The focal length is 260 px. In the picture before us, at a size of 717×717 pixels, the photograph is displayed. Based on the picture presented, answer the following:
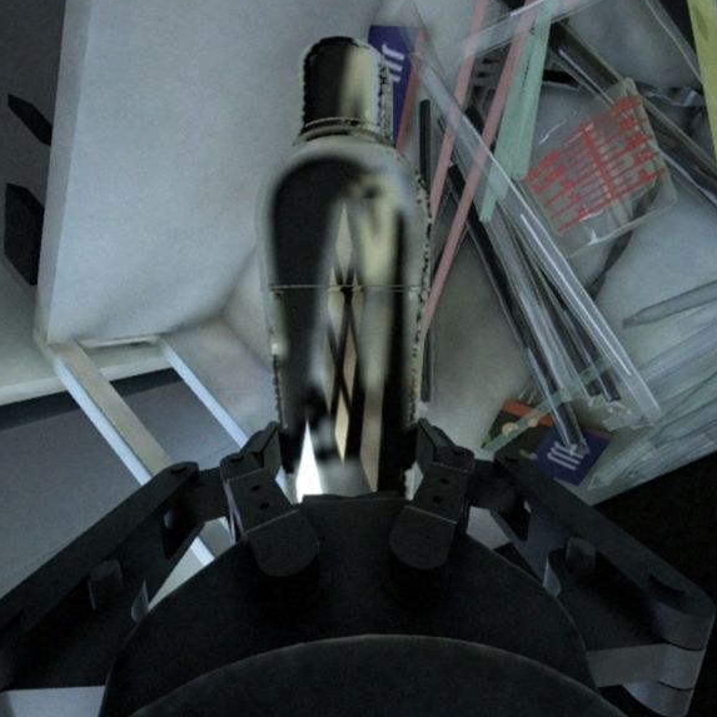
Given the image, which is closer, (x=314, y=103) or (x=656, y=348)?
(x=314, y=103)

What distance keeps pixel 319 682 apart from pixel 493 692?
0.044ft

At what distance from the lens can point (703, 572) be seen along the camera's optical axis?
106 millimetres

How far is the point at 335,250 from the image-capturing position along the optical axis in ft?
0.266

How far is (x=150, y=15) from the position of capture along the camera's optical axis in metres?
0.102

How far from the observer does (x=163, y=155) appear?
0.440ft

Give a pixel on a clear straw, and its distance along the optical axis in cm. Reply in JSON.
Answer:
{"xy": [602, 333], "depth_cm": 12.8}

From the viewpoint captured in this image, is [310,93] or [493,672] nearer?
[493,672]

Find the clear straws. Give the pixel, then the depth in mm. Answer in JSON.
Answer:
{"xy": [482, 35], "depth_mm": 114}

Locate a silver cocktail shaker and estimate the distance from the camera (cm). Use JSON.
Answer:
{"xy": [315, 249], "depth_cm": 8.2}

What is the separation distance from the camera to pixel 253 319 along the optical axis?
0.239 meters

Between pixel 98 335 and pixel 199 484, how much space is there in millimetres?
163

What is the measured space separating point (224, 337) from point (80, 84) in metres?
0.168

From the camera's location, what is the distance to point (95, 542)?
0.061 metres

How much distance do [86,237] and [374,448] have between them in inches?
7.05

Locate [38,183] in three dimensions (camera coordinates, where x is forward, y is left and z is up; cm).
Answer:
(13.4, 16.2, 8.8)

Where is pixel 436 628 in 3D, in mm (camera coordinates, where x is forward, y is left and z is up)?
(44, -14, -48)

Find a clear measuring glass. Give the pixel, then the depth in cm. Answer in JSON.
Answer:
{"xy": [594, 200], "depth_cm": 10.9}

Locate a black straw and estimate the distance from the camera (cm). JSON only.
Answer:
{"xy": [561, 327], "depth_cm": 14.3}

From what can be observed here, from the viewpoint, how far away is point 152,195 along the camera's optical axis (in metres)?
0.143

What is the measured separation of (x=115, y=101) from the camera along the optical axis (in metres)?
0.110

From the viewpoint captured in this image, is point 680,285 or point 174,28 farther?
point 680,285
